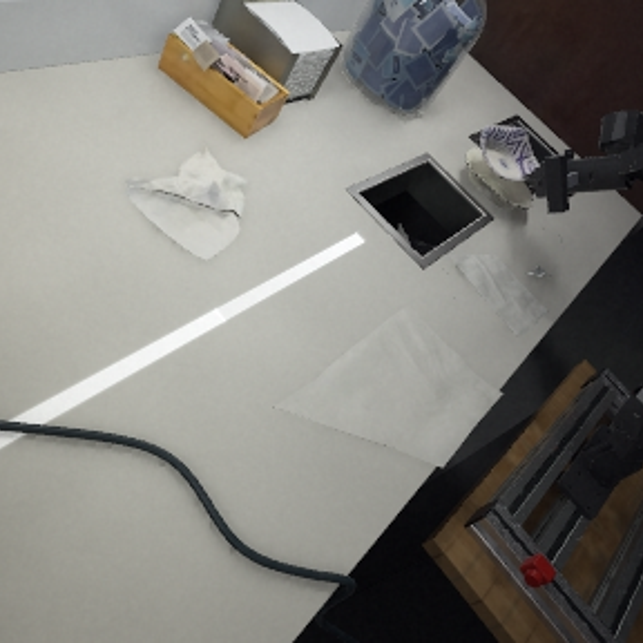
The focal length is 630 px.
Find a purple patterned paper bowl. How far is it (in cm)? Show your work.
Pixel: (516, 152)
Edges: (497, 125), (518, 180)
Size in the image = √((518 - 497)² + (180 - 125)²) = 59 px
Actual size ≈ 11.5 cm
Depth = focal length · actual size / size in the image = 630 · 11.5 / 59 = 122.8 cm
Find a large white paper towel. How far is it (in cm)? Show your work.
Pixel: (387, 387)
Edges: (341, 357), (448, 458)
Size in the image = √((448 - 341)² + (458 - 357)²) = 147 px
Actual size ≈ 18.2 cm
Depth = focal length · actual size / size in the image = 630 · 18.2 / 147 = 78.0 cm
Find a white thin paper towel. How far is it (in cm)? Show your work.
Pixel: (512, 311)
Edges: (467, 254), (534, 325)
Size in the image = √((534 - 467)² + (325 - 254)²) = 98 px
Actual size ≈ 16.2 cm
Depth = focal length · actual size / size in the image = 630 · 16.2 / 98 = 104.1 cm
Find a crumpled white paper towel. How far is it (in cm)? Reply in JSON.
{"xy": [195, 173], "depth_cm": 85.7}
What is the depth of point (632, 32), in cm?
141.2
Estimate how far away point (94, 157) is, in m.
0.81
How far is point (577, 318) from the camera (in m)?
2.81
